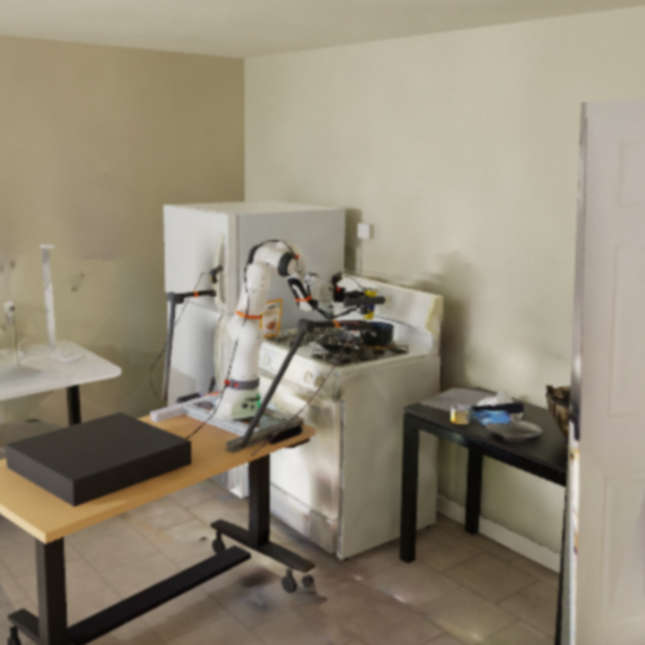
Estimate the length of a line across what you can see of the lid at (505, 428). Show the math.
Physical span ≈ 21.5 cm
Endpoints: (487, 428), (540, 428)
Span in pixels = 540 − 487 = 53 px
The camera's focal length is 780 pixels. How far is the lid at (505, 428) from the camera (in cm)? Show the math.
Distance = focal length × physical span ÷ span in pixels = 780 × 21.5 ÷ 53 = 316.4 cm
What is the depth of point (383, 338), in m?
3.68
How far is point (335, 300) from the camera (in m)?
3.70
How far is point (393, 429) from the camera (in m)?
3.66
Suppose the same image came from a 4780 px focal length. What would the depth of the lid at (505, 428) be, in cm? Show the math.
Distance = focal length × physical span ÷ span in pixels = 4780 × 21.5 ÷ 53 = 1939.1 cm
